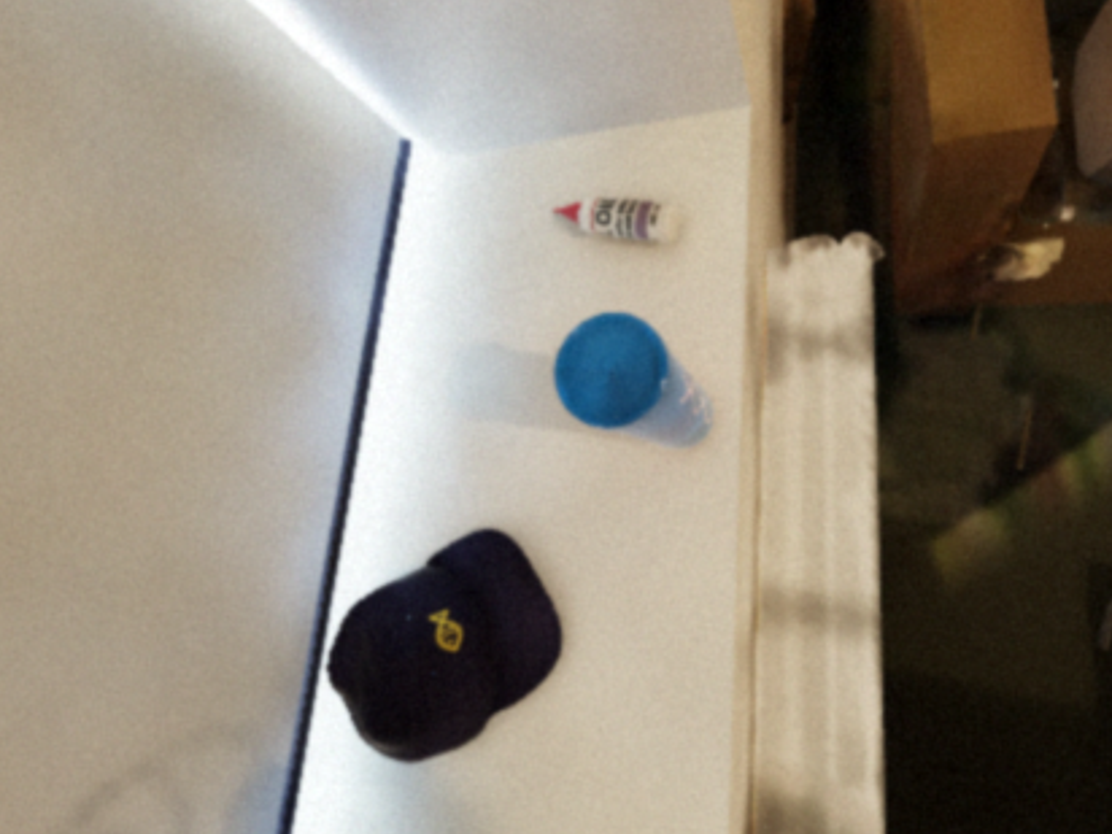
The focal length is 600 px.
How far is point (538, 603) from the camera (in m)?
0.589
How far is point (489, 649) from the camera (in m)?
0.592
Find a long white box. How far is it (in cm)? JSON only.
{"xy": [816, 546], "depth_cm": 64.5}
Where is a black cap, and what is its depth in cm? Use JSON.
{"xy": [476, 649], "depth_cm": 57.9}
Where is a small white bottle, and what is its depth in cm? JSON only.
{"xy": [592, 214], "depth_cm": 65.2}
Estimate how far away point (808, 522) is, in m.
0.654
